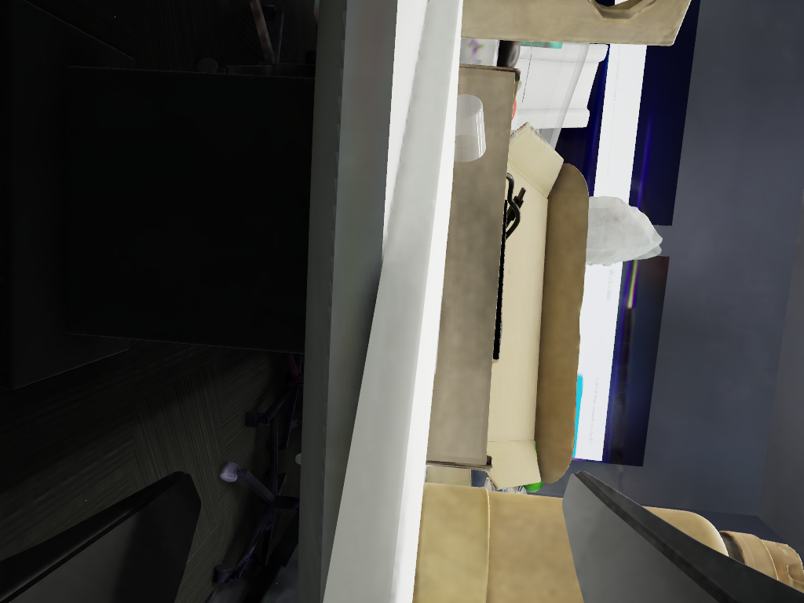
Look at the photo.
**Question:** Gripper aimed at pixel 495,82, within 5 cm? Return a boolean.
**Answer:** False

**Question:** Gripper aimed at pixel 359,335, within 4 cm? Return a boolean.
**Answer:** True

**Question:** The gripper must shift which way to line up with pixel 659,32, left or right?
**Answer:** right

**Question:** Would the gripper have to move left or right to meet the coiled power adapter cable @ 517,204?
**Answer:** right

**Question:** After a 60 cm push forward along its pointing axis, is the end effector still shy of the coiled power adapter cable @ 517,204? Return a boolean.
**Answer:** False

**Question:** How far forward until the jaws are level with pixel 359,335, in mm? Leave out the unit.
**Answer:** 26

